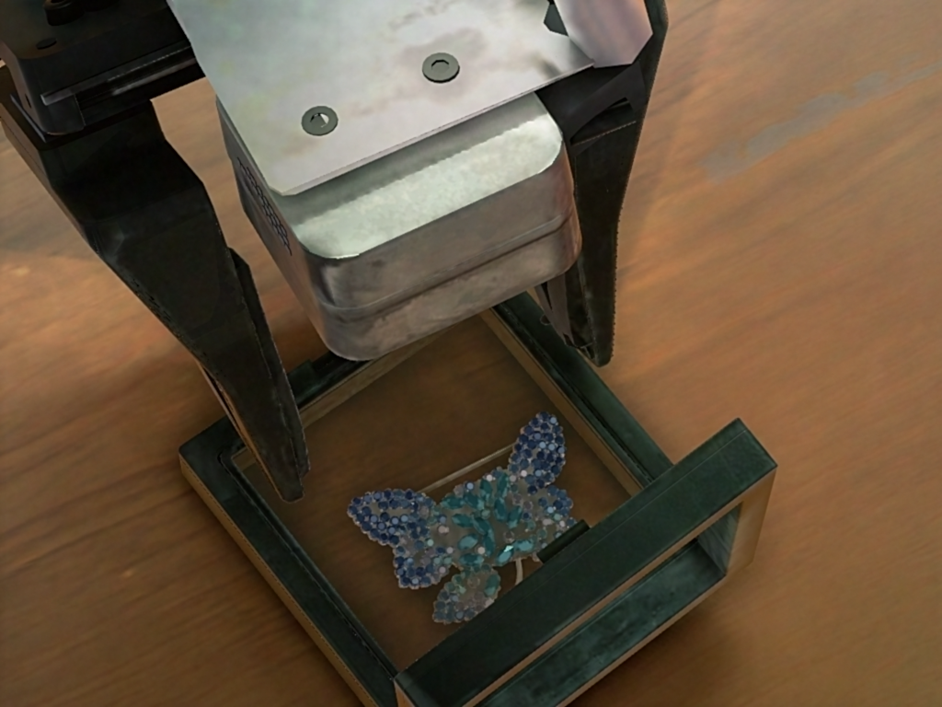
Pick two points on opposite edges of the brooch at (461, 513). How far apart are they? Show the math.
Real span ≈ 3.3 cm
Edges: (390, 546), (562, 467)
Span in the image = sqrt((562 - 390)^2 + (546 - 467)^2) = 189 px
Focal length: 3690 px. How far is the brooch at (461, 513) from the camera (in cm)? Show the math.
Distance from the camera = focal length * real span / span in the image = 3690 * 3.3 / 189 = 64.4 cm
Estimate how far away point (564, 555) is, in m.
0.573
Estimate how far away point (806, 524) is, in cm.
65.7
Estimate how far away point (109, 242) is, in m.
0.578
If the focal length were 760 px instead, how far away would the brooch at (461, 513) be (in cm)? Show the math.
Distance from the camera = focal length * real span / span in the image = 760 * 3.3 / 189 = 13.3 cm
